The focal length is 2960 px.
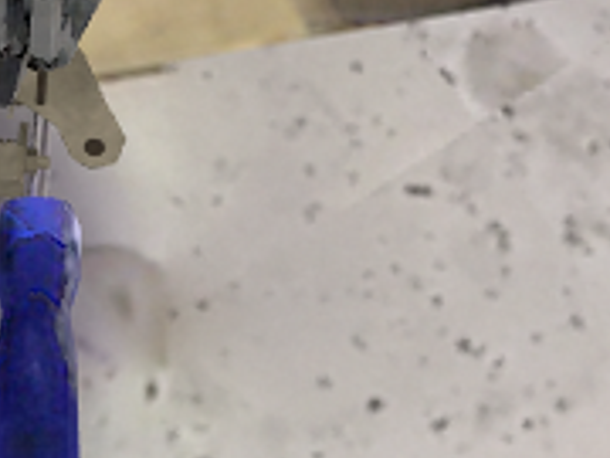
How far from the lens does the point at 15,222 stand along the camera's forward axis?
865 mm

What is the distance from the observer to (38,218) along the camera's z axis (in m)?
0.865

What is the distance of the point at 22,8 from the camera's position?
74.1 cm

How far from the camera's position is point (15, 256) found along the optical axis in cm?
86.2

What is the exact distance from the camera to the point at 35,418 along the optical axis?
0.846m

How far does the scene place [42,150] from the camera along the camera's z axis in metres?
0.882
